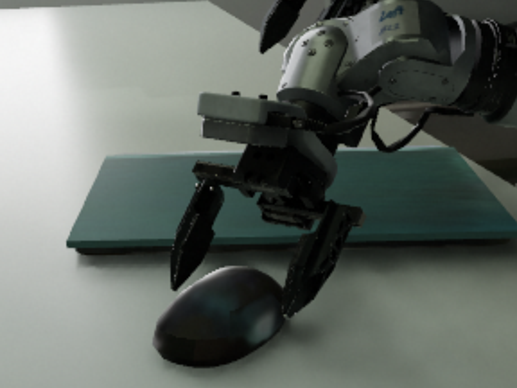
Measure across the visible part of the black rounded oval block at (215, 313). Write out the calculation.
Real size: about 5.6 cm
Edges: (195, 283), (245, 357)
Size in pixels = sqrt((245 - 195)^2 + (357 - 283)^2) = 89 px
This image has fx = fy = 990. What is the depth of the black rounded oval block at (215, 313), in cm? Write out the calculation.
Depth = focal length * real size / size in pixels = 990 * 5.6 / 89 = 62.3 cm
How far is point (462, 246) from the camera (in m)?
0.761
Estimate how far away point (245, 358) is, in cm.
59.6
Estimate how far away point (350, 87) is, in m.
0.656
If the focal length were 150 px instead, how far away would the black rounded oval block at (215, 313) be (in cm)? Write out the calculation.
Depth = focal length * real size / size in pixels = 150 * 5.6 / 89 = 9.4 cm
